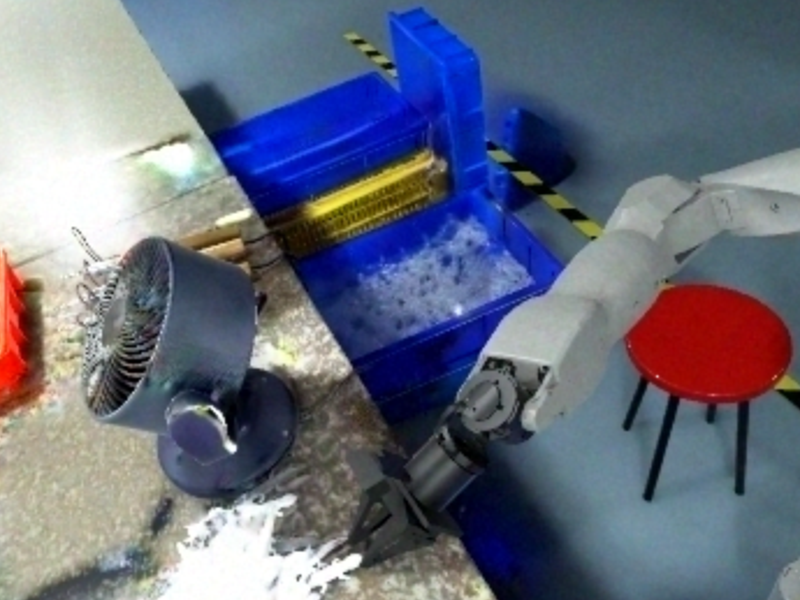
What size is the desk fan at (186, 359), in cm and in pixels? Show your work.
True size ≈ 28.9 cm
Opposite edges: (103, 289), (291, 446)
Apparent size = √((291 − 103)² + (446 − 289)²) = 245 px
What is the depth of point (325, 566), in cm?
74.7
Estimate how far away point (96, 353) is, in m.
0.75
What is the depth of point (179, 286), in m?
0.69
